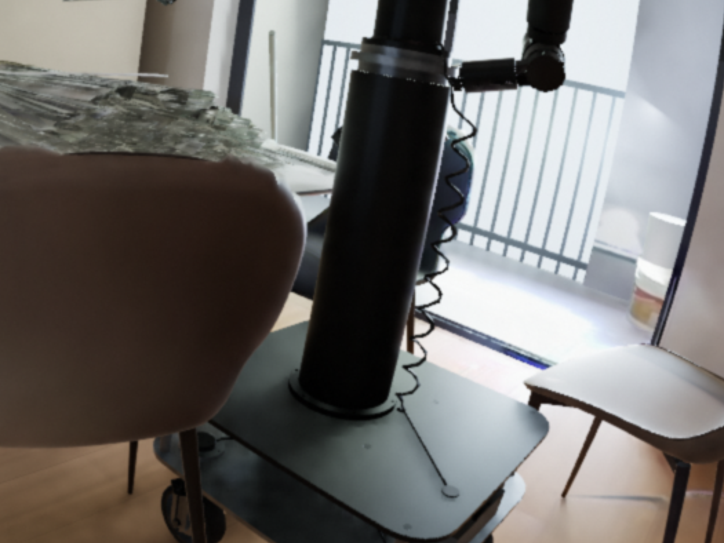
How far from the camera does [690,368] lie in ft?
4.81

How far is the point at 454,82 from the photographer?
4.928 ft

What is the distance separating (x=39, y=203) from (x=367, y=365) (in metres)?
0.66

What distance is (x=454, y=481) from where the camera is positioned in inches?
39.56

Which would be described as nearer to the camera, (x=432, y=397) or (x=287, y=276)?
(x=287, y=276)

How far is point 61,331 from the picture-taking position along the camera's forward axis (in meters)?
0.67

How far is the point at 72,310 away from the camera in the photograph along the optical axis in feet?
2.19

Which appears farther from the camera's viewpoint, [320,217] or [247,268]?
[320,217]

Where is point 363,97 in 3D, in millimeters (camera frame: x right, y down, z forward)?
(6, -265, 999)

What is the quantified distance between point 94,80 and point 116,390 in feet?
1.93

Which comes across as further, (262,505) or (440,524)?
(262,505)

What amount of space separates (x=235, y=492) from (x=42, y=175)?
708 millimetres

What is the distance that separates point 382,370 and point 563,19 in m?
0.88

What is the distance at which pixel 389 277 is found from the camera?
1.07 meters

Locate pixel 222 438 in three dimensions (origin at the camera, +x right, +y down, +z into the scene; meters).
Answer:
(-0.254, 0.318, 1.213)

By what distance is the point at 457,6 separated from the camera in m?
2.46

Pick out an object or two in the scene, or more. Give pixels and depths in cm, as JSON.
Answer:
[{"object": "beige chair", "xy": [600, 379], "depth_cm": 133.6}]

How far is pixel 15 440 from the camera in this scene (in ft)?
2.44
